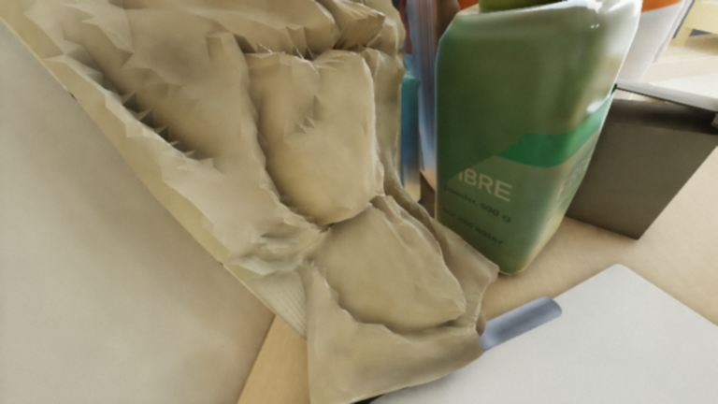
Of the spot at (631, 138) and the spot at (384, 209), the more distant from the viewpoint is the spot at (631, 138).
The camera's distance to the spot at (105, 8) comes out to 68mm.
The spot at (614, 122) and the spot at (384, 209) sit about 183mm from each other.
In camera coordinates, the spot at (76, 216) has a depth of 97mm.
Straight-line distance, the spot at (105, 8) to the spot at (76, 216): 77mm.
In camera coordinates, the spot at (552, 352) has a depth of 154mm.
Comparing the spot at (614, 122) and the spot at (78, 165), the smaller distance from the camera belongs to the spot at (78, 165).
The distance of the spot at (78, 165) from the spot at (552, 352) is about 259mm.
